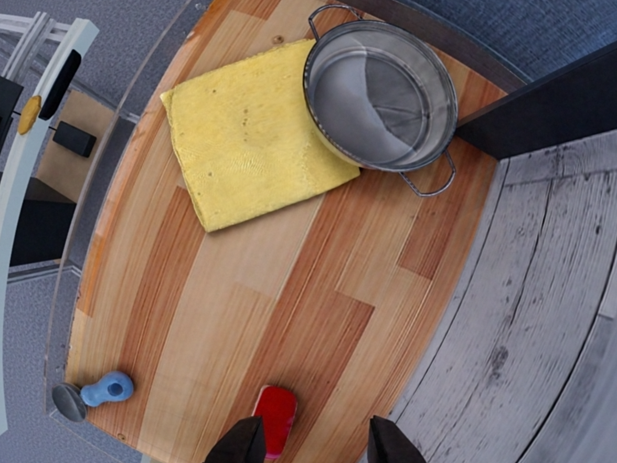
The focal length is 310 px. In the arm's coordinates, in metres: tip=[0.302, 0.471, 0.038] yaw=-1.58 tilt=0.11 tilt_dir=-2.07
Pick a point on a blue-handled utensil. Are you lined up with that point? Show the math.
Blue-handled utensil: pixel (73, 408)
Where the gripper would land: (309, 370)
Error right in the picture: about -0.202 m
Error up in the picture: about -0.055 m
Picture right, in the arm's axes = (cos(yaw), sin(yaw)) = (cos(-1.58), sin(-1.58)) = (-0.009, -1.000)
Picture up, in the arm's axes = (-sin(yaw), cos(yaw)) = (1.000, -0.009)
Move = error right * picture right + error up * picture up = -0.202 * (-0.009, -1.000) + (-0.055) * (1.000, -0.009) = (-0.053, 0.202) m
Goal = tip + move = (0.302, 0.471) + (-0.053, 0.202) = (0.249, 0.673) m
Length of the move = sqrt((-0.053)^2 + 0.202^2) = 0.209 m
Lined up (within 0.02 m)? 0.209 >= 0.02, so no
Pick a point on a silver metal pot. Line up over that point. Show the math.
Silver metal pot: pixel (376, 65)
Where the gripper would land: (309, 370)
Error right in the picture: about 0.046 m
Error up in the picture: about 0.208 m
Picture right, in the arm's axes = (cos(yaw), sin(yaw)) = (cos(-1.58), sin(-1.58)) = (-0.009, -1.000)
Picture up, in the arm's axes = (-sin(yaw), cos(yaw)) = (1.000, -0.009)
Move = error right * picture right + error up * picture up = 0.046 * (-0.009, -1.000) + 0.208 * (1.000, -0.009) = (0.208, -0.048) m
Goal = tip + move = (0.302, 0.471) + (0.208, -0.048) = (0.510, 0.423) m
Length of the move = sqrt(0.208^2 + (-0.048)^2) = 0.213 m
Already lined up (within 0.02 m)? 0.213 >= 0.02, so no
